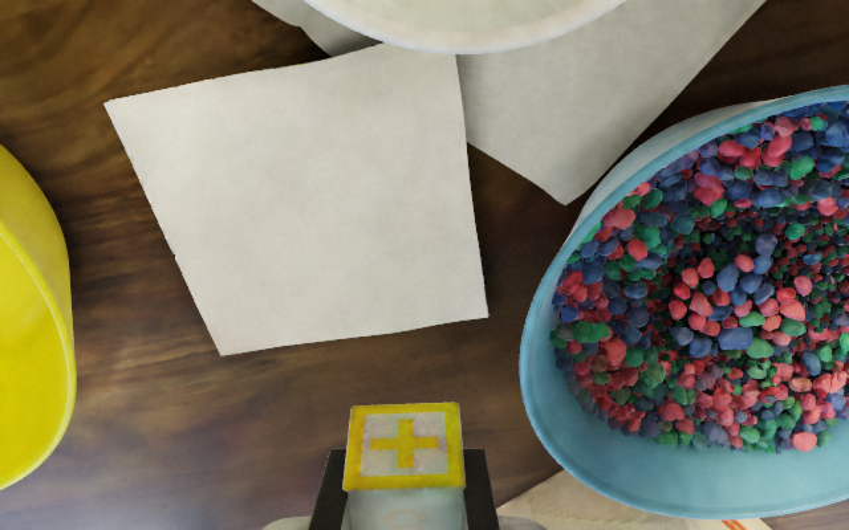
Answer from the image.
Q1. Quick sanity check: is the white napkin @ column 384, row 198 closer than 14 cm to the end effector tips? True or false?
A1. True.

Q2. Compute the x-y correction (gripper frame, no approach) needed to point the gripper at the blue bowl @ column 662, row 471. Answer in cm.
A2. Move 10 cm right and 5 cm down.

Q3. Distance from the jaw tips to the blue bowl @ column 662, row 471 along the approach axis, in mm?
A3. 78 mm forward.

